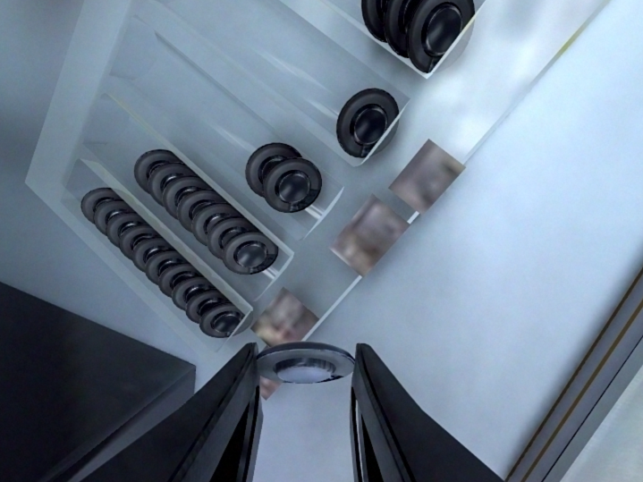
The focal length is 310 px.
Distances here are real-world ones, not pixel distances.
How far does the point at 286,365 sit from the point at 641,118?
0.173 metres

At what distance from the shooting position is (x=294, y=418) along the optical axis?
0.705ft

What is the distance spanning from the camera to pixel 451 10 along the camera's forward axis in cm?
12.4

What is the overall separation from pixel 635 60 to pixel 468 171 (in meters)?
0.074

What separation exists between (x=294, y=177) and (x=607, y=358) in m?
0.164

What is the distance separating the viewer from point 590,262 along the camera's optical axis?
14.5cm

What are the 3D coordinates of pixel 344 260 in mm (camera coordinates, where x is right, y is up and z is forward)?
(12, -10, 154)

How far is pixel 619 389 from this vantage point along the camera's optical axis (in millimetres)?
124

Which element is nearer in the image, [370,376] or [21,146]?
[370,376]

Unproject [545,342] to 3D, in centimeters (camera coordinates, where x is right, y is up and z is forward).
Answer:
(11.3, -5.1, 15.7)

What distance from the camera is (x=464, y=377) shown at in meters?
0.173

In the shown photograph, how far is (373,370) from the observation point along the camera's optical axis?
0.257 ft

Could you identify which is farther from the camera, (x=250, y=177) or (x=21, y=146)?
(x=21, y=146)

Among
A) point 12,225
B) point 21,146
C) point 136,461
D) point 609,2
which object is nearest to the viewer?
point 136,461

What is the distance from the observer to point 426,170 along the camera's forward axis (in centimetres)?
13.5

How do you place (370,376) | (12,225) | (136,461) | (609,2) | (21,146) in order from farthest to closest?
1. (12,225)
2. (21,146)
3. (609,2)
4. (370,376)
5. (136,461)

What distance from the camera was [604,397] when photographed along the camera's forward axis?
0.425ft

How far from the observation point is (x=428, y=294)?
0.171 meters

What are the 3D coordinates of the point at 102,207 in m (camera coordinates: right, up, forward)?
(-0.138, 0.021, 0.196)

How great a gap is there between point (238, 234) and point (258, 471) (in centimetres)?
18.8

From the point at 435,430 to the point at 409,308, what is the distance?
0.124 meters

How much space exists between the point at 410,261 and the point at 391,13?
0.377 feet

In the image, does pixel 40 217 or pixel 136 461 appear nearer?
pixel 136 461
